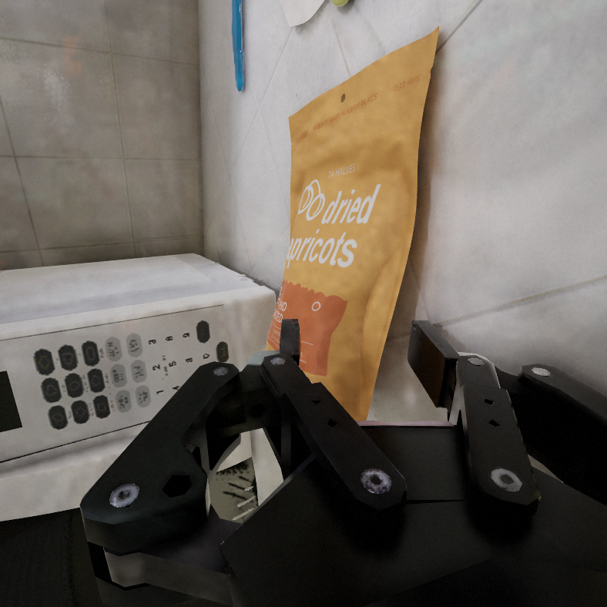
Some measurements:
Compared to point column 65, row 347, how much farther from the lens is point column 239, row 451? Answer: 3 inches.
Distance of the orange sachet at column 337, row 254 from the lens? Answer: 7 inches.
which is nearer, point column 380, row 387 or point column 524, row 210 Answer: Point column 524, row 210.
